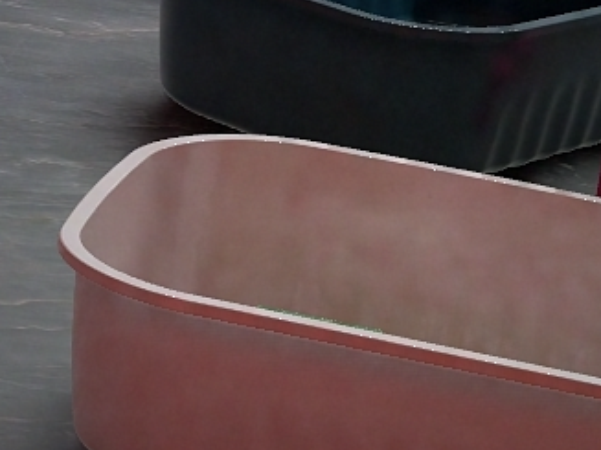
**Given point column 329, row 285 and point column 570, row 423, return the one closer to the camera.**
Point column 570, row 423.

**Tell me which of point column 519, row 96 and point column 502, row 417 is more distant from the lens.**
Point column 519, row 96.

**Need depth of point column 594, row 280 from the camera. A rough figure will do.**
Around 44 in.

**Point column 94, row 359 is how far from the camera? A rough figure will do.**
Around 40 in.

